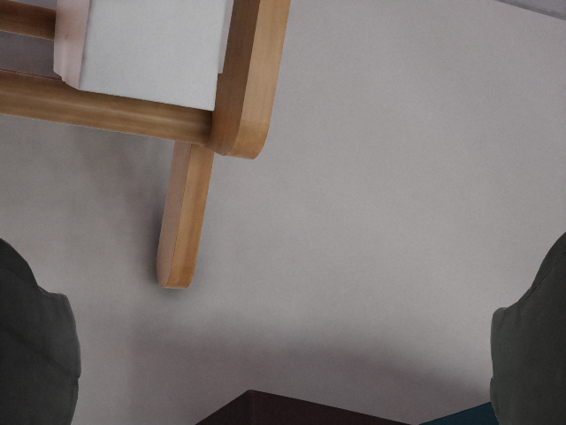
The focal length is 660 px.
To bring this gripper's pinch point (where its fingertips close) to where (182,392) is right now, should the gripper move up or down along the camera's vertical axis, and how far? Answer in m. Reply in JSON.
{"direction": "down", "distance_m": 0.065}

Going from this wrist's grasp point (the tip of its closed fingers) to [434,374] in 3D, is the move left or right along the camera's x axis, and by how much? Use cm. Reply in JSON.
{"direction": "right", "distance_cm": 8.1}

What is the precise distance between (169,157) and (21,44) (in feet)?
0.332

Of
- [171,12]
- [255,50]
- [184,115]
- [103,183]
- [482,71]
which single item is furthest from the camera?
[482,71]

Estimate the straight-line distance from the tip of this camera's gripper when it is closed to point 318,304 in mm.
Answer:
248

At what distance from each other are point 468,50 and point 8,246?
516 mm

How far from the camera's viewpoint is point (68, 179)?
32.4 centimetres

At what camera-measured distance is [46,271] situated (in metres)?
0.294

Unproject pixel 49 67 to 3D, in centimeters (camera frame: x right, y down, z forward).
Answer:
(-12.6, -7.8, 35.7)

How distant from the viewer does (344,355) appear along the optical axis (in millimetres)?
331

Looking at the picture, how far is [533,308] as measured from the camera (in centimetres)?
8.1

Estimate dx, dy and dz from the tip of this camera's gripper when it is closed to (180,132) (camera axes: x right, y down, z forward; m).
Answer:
(-0.038, -0.044, 0.154)

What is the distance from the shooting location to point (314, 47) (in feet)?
1.506

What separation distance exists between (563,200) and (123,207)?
0.319 metres

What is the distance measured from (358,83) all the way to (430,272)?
5.77 inches

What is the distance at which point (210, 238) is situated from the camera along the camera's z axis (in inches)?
13.30

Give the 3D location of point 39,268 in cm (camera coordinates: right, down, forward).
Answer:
(-10.8, 2.5, 29.3)

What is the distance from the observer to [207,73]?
0.195 metres

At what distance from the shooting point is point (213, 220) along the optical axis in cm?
34.5

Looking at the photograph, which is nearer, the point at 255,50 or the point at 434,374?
the point at 255,50

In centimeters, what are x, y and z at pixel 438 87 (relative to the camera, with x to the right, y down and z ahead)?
(11.6, -9.3, 49.2)

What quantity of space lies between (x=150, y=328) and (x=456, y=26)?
0.387 meters

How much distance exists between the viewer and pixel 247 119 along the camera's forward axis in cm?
22.5

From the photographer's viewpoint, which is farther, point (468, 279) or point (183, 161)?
point (468, 279)

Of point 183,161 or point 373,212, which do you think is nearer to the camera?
point 183,161

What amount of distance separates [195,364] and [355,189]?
155 millimetres

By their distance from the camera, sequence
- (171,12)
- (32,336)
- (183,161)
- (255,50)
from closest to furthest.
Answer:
(32,336)
(171,12)
(255,50)
(183,161)
